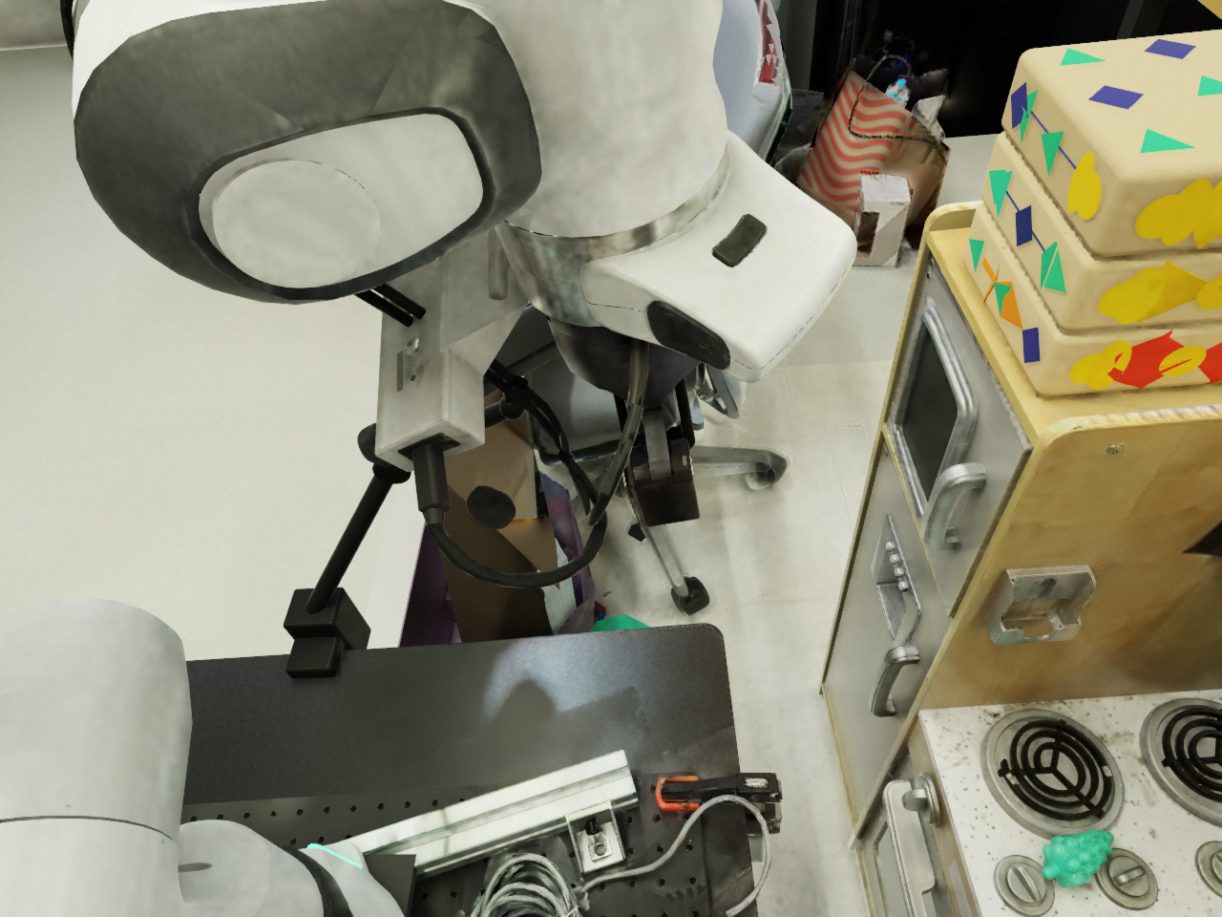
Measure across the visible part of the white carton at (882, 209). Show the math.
True span ~ 25.1 cm
Opposite edges: (876, 266), (886, 174)
Span in pixels = sqrt((886 - 876)**2 + (266 - 174)**2) = 93 px
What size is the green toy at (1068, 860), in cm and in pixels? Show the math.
True span ~ 6.3 cm
Opposite edges: (1043, 865), (1111, 852)
Span in pixels = sqrt((1111 - 1043)**2 + (865 - 852)**2) = 69 px
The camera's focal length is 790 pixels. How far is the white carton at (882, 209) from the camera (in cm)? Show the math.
Depth = focal length * true span / span in pixels = 790 * 25.1 / 93 = 213.2 cm
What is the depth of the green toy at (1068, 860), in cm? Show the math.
Depth = focal length * true span / span in pixels = 790 * 6.3 / 69 = 72.1 cm
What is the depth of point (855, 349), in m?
2.086
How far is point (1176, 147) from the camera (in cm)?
45.4
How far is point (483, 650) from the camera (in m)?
0.826
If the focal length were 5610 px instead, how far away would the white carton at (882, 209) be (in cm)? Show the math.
Depth = focal length * true span / span in pixels = 5610 * 25.1 / 93 = 1514.1 cm
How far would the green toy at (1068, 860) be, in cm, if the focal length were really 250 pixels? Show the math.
Depth = focal length * true span / span in pixels = 250 * 6.3 / 69 = 22.8 cm
